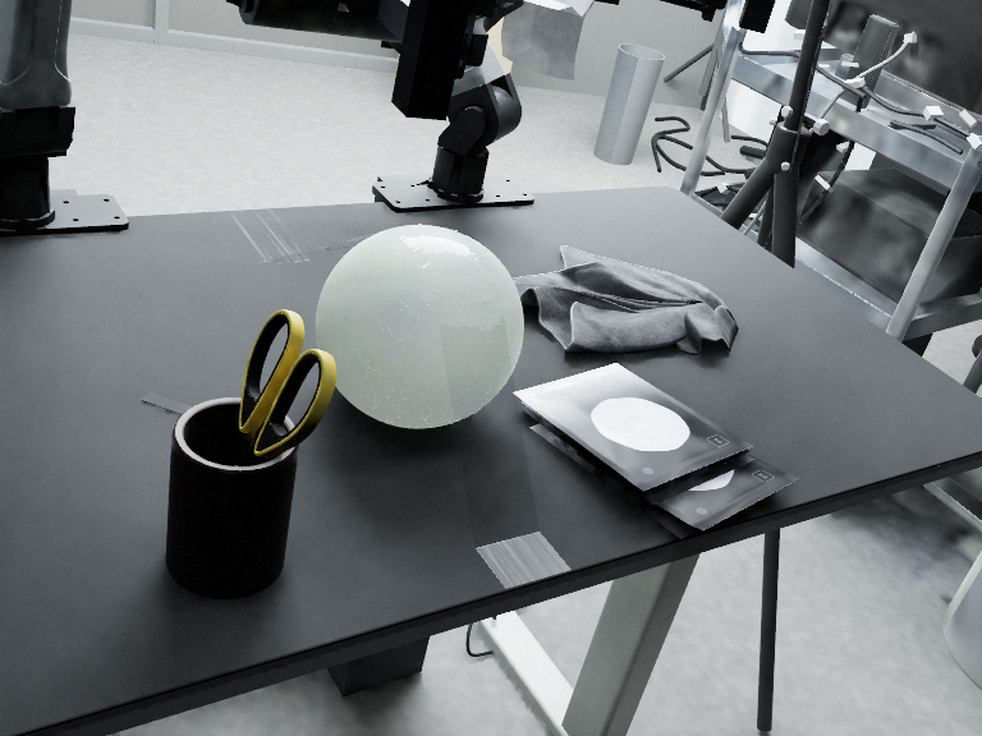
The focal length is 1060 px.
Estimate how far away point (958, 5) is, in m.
2.022
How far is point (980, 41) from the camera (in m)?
1.995
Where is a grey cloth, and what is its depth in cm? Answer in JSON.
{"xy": [574, 303], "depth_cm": 108.3}
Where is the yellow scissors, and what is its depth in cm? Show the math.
Position in the image: (281, 398)
Endpoints: (274, 457), (301, 320)
Span in pixels = sqrt((301 - 274)^2 + (457 - 320)^2) = 140 px
Physical span: about 8.6 cm
Distance from the camera = focal length * physical span / span in pixels = 1060 * 8.6 / 140 = 65.1 cm
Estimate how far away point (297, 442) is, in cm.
63.8
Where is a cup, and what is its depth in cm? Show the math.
Position in the image: (228, 536)
Endpoints: (227, 599), (237, 397)
Span in pixels = sqrt((237 - 227)^2 + (599 - 397)^2) = 202 px
Physical span: about 13.0 cm
Distance from the camera = focal length * physical span / span in pixels = 1060 * 13.0 / 202 = 68.2 cm
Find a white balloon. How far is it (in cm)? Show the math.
Position in the image: (361, 325)
Endpoints: (339, 390), (494, 255)
Span in pixels = sqrt((494 - 339)^2 + (390 - 255)^2) = 206 px
Physical span: about 16.1 cm
Distance from the camera = focal length * physical span / span in pixels = 1060 * 16.1 / 206 = 82.8 cm
